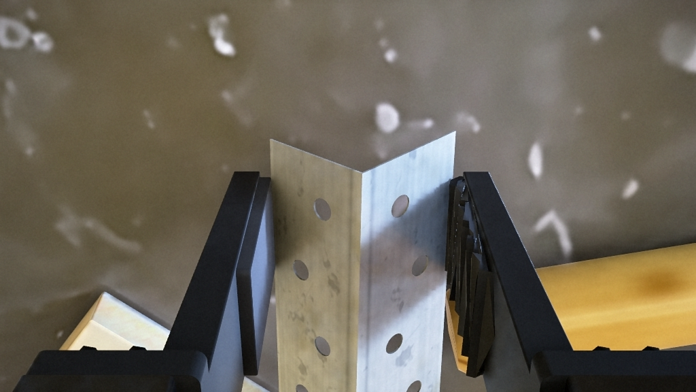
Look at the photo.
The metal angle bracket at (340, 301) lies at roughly 188 mm from the camera.
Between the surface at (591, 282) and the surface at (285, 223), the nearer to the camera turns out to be the surface at (285, 223).
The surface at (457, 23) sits 212 mm from the camera.
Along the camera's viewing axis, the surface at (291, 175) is 185 mm out.
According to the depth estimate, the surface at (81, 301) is 248 mm from the camera.
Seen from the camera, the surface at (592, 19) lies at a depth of 213 mm.
